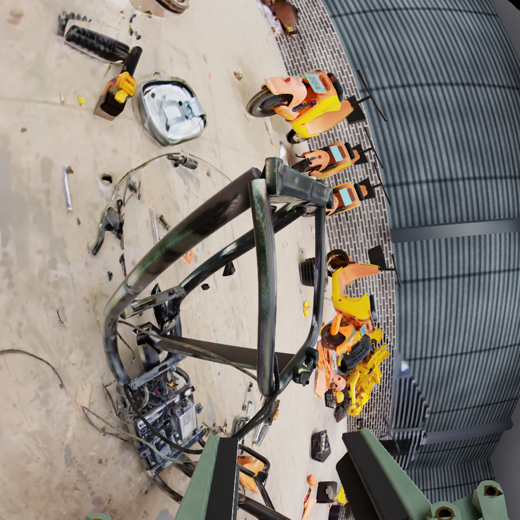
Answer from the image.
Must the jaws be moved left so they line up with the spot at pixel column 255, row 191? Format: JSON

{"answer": true}

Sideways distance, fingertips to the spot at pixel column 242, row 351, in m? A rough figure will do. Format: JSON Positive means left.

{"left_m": 0.03}

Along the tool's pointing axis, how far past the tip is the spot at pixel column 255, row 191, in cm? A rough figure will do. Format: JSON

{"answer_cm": 14}

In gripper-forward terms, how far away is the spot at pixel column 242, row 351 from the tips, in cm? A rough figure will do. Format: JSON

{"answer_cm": 33}

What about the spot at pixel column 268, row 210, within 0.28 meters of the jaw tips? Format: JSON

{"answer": true}

